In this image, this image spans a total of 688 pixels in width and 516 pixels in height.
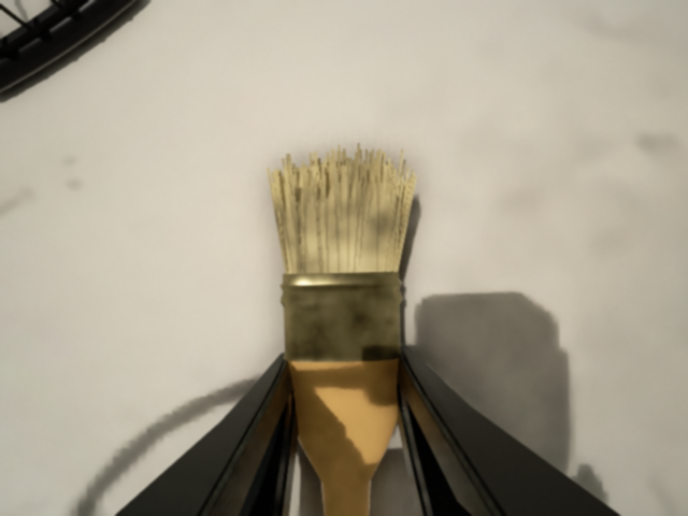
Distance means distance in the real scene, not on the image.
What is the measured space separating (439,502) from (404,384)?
0.027 m

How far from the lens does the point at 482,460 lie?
42 mm

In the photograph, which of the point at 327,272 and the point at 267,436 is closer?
the point at 267,436

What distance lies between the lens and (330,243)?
80 mm

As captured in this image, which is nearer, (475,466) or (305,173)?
(475,466)

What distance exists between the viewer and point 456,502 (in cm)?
6.4

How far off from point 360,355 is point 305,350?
0.017 metres

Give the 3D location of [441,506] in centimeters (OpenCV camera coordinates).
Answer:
(2.4, 6.2, 6.3)

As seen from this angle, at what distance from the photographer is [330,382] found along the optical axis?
0.081 meters

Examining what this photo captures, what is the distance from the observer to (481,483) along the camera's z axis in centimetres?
3.9

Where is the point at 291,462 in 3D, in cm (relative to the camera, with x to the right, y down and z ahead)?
(-1.5, 6.0, 7.4)

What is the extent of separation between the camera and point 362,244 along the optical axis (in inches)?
3.13

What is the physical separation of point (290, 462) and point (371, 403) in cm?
2.8

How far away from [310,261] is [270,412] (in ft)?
0.136

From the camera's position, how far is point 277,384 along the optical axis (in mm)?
69

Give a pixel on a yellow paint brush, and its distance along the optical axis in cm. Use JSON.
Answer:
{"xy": [335, 399], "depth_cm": 8.1}

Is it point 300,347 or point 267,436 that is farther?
point 300,347

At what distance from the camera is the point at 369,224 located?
0.259 feet
